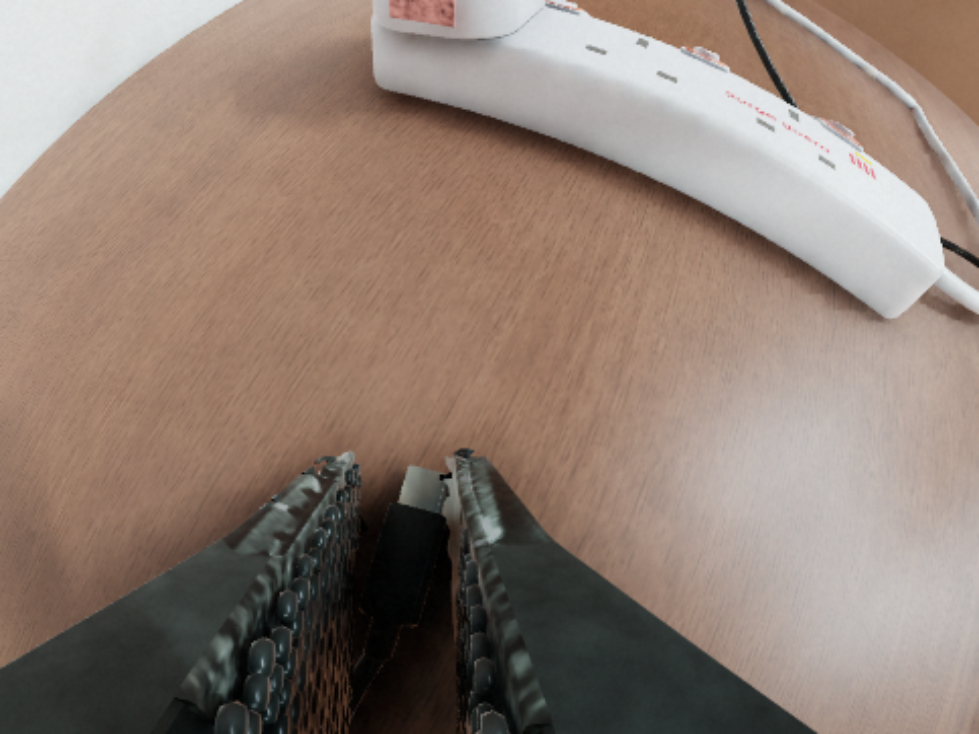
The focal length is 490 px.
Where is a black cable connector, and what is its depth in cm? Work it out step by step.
Location: (422, 497)
Opposite edges: (373, 555), (433, 572)
Span in pixels = sqrt((433 - 373)**2 + (572 - 555)**2) = 62 px
True span ~ 1.1 cm
Depth = focal length * true span / span in pixels = 490 * 1.1 / 62 = 8.7 cm
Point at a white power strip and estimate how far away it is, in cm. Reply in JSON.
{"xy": [665, 130], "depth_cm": 11.0}
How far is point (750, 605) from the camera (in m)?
0.084
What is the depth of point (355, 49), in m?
0.157
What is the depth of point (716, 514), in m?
0.092
